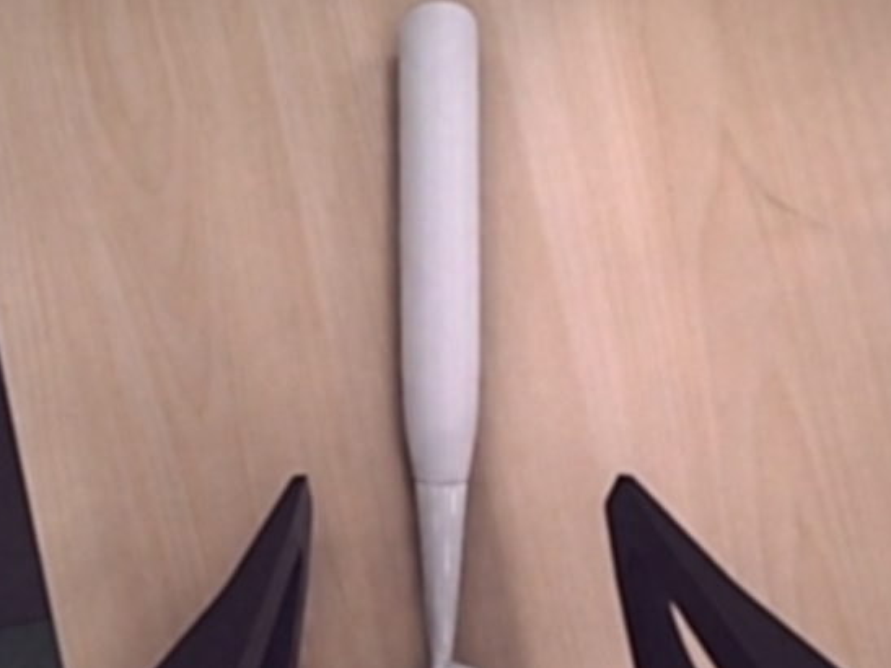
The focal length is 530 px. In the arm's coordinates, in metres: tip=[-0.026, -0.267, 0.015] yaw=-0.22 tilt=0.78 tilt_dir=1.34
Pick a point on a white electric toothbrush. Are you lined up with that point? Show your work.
White electric toothbrush: pixel (438, 457)
Spot straight below the gripper: (447, 461)
Offset right in the image ≈ -0.003 m
Offset up in the image ≈ 0.001 m
Image right, in the arm's axes = (cos(yaw), sin(yaw)) = (cos(-0.22), sin(-0.22)) = (0.976, -0.218)
Image up, in the arm's axes = (-sin(yaw), cos(yaw)) = (0.218, 0.976)
Move = offset right × image right + offset up × image up = -0.003 × (0.976, -0.218) + 0.001 × (0.218, 0.976) = (-0.003, 0.002) m
Target = tip + move = (-0.026, -0.267) + (-0.003, 0.002) = (-0.029, -0.265) m
Length of the move = √((-0.003)² + 0.002²) = 0.004 m
Lined up (within 0.02 m)? 0.004 < 0.02, so yes
